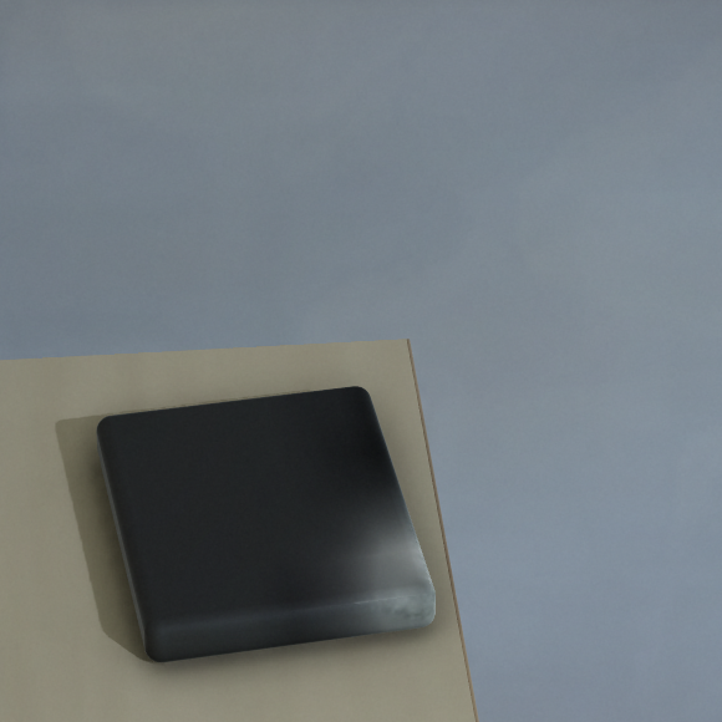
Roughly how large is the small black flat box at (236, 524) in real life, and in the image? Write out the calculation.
Real size: about 8.8 cm
Endpoints: (119, 541), (405, 502)
Apparent size = sqrt((405 - 119)^2 + (541 - 502)^2) = 289 px
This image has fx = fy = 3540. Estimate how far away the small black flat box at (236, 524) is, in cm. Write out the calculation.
Depth = focal length * real size / apparent size = 3540 * 8.8 / 289 = 107.8 cm
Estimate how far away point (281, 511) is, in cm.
107.5
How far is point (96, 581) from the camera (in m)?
1.073
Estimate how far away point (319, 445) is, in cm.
109.9
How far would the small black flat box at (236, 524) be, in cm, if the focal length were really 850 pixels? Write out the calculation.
Depth = focal length * real size / apparent size = 850 * 8.8 / 289 = 25.9 cm
